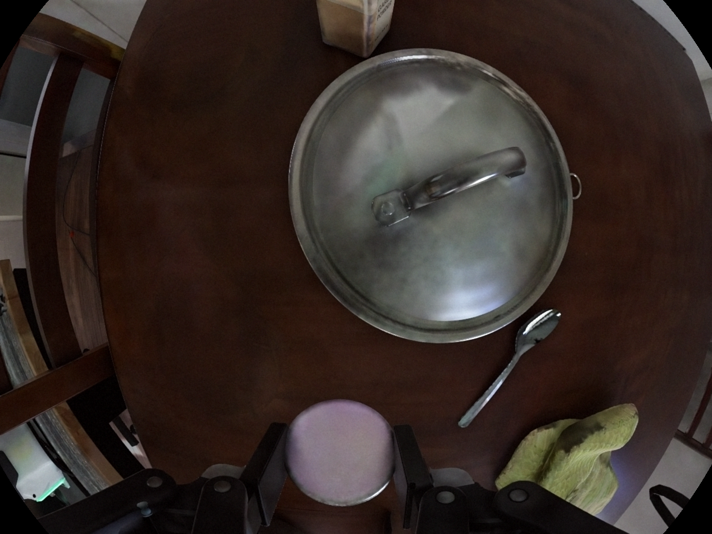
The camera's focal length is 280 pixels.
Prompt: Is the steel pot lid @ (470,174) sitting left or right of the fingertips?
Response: Right.

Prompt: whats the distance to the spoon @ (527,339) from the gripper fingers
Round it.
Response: 18 cm.

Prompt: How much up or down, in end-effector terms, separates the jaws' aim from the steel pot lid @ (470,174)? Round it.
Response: 11 cm up.

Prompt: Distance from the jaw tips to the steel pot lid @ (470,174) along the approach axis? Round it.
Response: 1 cm.

